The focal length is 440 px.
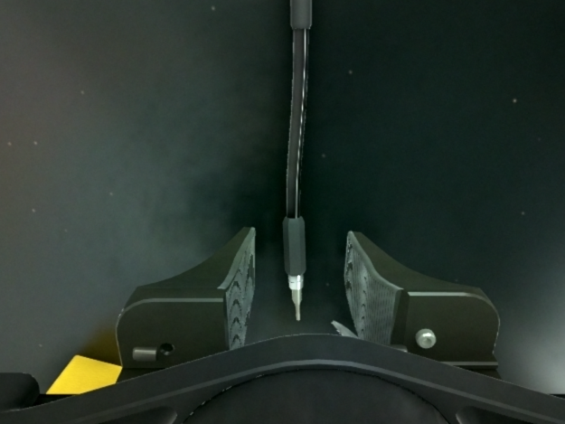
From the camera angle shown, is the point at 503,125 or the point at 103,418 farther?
the point at 503,125

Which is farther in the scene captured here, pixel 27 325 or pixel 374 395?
pixel 27 325

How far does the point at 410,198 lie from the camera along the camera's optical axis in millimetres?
175

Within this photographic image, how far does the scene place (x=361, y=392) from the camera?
0.070 meters

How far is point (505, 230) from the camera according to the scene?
0.179 m

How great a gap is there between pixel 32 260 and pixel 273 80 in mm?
123

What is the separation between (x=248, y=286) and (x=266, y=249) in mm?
33

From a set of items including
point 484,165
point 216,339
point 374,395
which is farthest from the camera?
point 484,165

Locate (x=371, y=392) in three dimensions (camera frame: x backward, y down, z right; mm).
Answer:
(-71, 29, 14)

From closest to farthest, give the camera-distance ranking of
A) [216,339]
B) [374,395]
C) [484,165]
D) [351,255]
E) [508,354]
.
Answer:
1. [374,395]
2. [216,339]
3. [351,255]
4. [484,165]
5. [508,354]

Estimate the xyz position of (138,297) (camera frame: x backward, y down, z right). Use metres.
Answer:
(-0.095, 0.019, -0.031)

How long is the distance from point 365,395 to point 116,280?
0.461 ft

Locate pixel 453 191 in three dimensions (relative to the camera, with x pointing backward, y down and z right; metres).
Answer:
(-0.174, -0.008, 0.068)

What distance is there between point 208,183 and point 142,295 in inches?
3.26

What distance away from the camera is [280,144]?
169 mm

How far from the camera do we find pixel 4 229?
177mm

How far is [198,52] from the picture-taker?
160mm

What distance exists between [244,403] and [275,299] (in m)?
0.116

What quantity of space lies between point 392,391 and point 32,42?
0.544 feet

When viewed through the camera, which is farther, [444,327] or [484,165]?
[484,165]

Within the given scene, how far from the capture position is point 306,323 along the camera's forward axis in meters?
0.189

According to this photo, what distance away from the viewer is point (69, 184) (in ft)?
0.566

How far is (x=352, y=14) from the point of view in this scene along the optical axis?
0.157 meters
